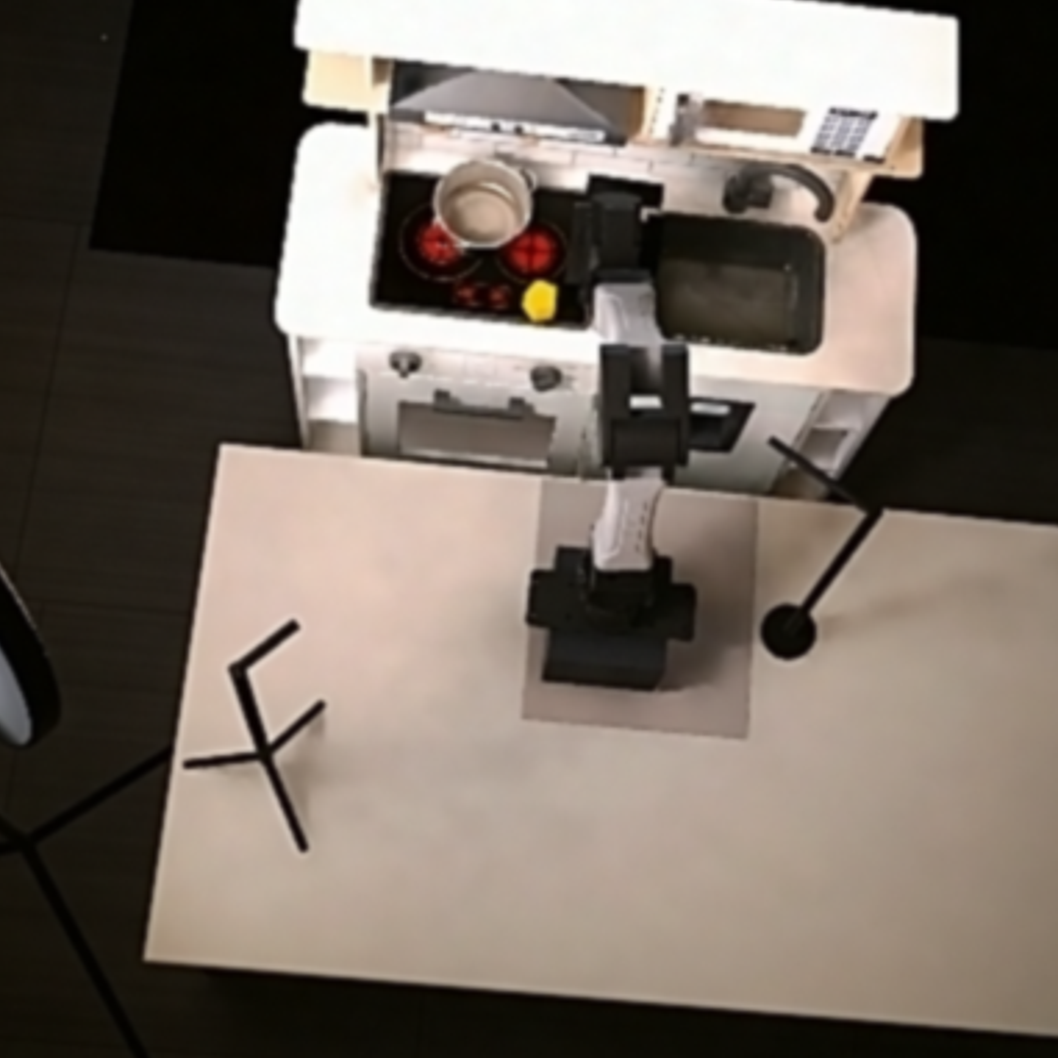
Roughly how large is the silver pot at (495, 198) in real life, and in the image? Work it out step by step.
Real size: about 12.7 cm
Edge pixels: (471, 257), (490, 161)
Size in pixels = sqrt((490 - 471)^2 + (257 - 161)^2) = 98 px
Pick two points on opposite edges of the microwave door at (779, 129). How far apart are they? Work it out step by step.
Real size: about 26.6 cm
Edge pixels: (655, 116), (888, 142)
Size in pixels = sqrt((888 - 655)^2 + (142 - 116)^2) = 234 px
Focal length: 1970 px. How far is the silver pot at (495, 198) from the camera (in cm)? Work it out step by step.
Distance = focal length * real size / size in pixels = 1970 * 12.7 / 98 = 255.3 cm
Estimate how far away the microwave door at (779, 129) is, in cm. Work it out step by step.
Distance = focal length * real size / size in pixels = 1970 * 26.6 / 234 = 223.9 cm
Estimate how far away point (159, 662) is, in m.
2.83
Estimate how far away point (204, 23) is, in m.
3.19
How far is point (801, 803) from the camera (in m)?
2.41
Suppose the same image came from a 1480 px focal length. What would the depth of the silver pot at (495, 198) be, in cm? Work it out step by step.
Distance = focal length * real size / size in pixels = 1480 * 12.7 / 98 = 191.8 cm
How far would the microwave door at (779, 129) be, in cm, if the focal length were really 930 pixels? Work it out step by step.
Distance = focal length * real size / size in pixels = 930 * 26.6 / 234 = 105.7 cm
